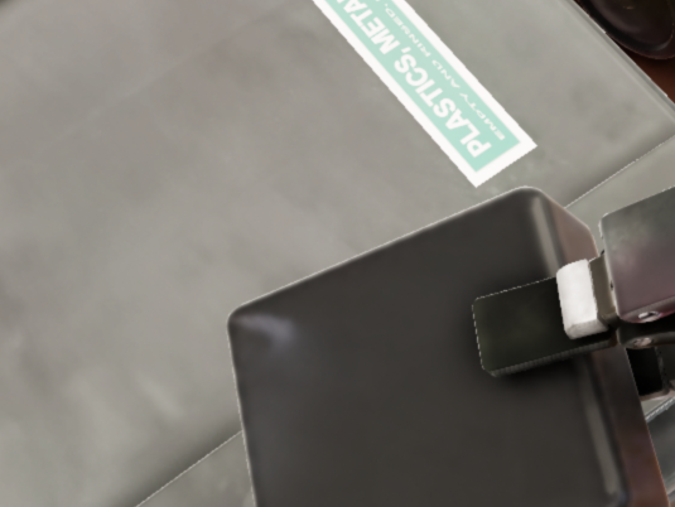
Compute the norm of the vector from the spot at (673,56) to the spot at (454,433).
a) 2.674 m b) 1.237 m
b
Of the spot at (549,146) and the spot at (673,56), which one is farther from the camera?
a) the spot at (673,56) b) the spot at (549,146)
a
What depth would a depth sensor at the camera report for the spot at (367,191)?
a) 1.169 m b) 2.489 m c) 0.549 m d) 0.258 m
c
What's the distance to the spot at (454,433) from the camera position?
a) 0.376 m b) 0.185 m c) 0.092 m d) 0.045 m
a
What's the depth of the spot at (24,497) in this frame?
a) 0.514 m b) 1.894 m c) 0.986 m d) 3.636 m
a
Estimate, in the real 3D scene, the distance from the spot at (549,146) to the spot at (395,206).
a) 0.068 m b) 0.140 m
a
